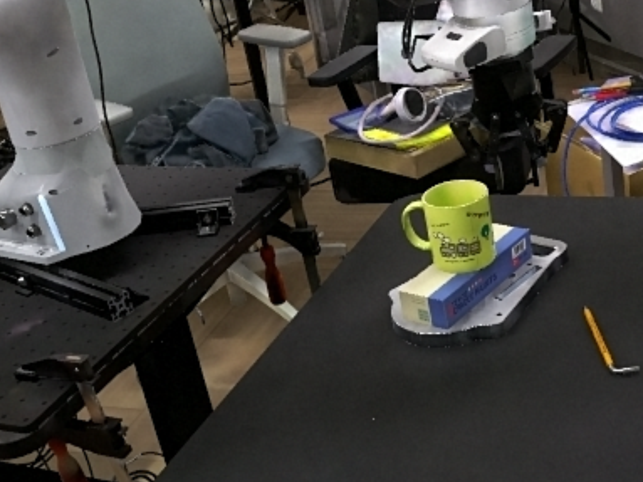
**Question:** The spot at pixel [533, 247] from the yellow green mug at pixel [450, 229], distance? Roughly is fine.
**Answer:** Estimated: 0.2 meters.

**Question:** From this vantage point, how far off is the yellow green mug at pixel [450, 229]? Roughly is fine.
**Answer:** Close to 1.4 meters.

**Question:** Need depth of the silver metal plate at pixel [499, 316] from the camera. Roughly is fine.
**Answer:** Its depth is about 1.4 meters.

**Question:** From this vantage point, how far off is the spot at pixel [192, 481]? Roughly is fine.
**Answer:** I'd say 1.3 meters.

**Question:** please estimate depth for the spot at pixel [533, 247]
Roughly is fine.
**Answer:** 1.6 meters from the camera.

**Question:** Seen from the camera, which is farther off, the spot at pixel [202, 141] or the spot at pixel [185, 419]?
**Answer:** The spot at pixel [202, 141], it's more distant.

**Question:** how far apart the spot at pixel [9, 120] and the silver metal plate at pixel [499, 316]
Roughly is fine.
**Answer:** Roughly 0.7 meters.

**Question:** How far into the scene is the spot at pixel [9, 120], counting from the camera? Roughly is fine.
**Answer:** 1.4 meters.

